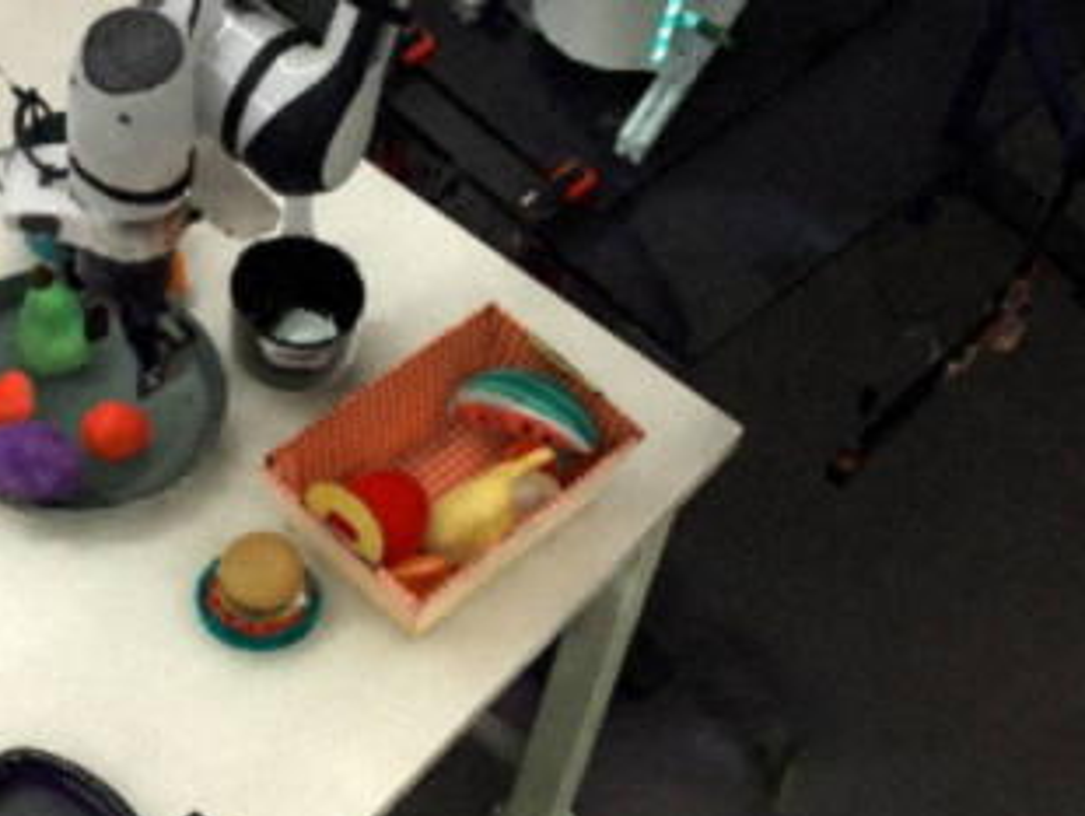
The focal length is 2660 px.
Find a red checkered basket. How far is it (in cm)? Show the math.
Pixel: (313, 481)
Edges: (326, 560), (566, 363)
Size in the image = √((566 − 326)² + (560 − 363)²) = 310 px
Actual size ≈ 26.2 cm
Distance from the camera = focal length × actual size ÷ size in the image = 2660 × 26.2 ÷ 310 = 224.8 cm
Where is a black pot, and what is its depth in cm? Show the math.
Pixel: (271, 330)
Edges: (227, 294), (366, 294)
Size in the image = 366 − 227 = 139 px
Actual size ≈ 11.9 cm
Distance from the camera = focal length × actual size ÷ size in the image = 2660 × 11.9 ÷ 139 = 227.7 cm
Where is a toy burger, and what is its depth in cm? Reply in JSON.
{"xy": [271, 576], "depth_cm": 207.7}
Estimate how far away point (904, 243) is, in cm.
350.9
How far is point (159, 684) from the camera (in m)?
2.087
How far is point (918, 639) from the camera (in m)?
3.182
